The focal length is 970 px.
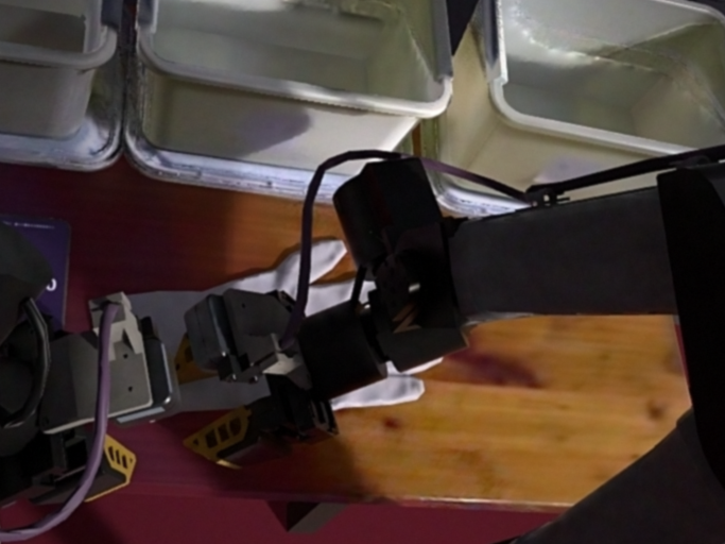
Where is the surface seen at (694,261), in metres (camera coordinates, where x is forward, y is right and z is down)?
(0.343, 0.115, -0.004)

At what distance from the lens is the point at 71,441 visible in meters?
0.55

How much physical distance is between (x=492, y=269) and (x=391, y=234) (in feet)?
0.38

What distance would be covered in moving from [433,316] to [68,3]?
17.51 inches

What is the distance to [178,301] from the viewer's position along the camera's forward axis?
70.8 centimetres

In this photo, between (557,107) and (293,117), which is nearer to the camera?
(293,117)

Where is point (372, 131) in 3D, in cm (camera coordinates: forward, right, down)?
(73.6, 0.7, -10.7)

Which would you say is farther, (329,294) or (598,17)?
(598,17)

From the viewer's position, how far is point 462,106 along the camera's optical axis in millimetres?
824

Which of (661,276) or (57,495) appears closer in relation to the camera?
(661,276)

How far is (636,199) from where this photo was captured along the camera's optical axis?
15.64 inches

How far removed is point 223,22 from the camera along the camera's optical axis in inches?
32.31

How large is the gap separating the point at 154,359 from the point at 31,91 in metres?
0.24

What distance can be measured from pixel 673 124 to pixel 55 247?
1.805ft

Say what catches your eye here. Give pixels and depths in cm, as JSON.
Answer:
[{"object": "white container", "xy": [234, 40], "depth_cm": 83.2}, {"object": "tray lid", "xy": [106, 113], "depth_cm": 76.0}]

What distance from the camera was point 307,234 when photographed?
1.802 feet

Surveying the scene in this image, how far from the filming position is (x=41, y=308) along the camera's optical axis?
66.9cm

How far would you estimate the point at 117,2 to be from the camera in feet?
2.15
